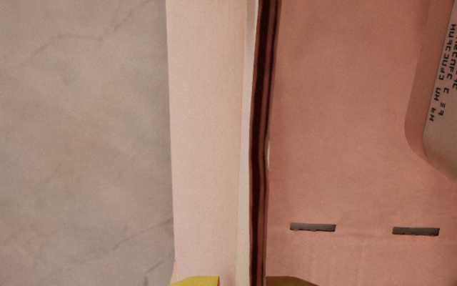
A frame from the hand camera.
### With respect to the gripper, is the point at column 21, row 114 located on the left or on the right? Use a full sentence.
Aligning the TCP with the point at column 21, row 114 requires a shift to the left.

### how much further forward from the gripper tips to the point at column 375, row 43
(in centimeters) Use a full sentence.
The point at column 375, row 43 lies ahead of the gripper tips, along the gripper axis, by 11.5 cm.

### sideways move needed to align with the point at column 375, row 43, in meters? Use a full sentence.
Taken left-right from the claw, the point at column 375, row 43 is located 0.051 m right.

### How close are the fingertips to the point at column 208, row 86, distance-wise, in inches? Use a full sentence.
Distance from the claw tips to the point at column 208, row 86 is estimated at 1.6 in.

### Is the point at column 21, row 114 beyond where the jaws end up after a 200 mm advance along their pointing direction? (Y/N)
N

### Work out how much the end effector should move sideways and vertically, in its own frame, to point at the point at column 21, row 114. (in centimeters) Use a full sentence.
To line the gripper up with the point at column 21, row 114 in its own frame, it should move 8.7 cm left and 2.3 cm down.

